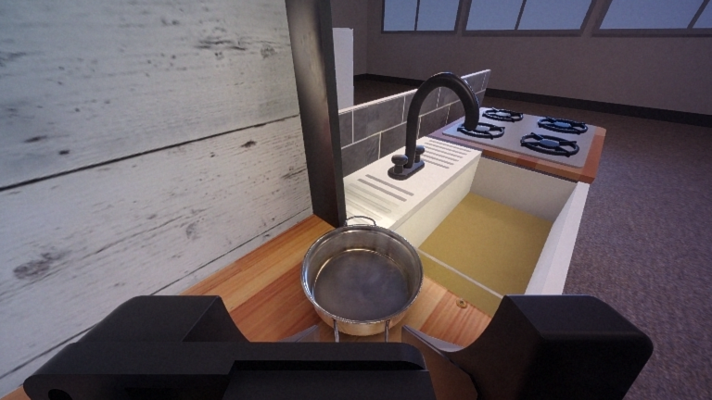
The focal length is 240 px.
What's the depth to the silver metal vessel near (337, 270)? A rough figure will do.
22 centimeters
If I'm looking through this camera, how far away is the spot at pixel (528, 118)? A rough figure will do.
60 centimeters
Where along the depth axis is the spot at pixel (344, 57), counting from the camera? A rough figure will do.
103 centimeters
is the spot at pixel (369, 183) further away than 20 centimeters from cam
Yes
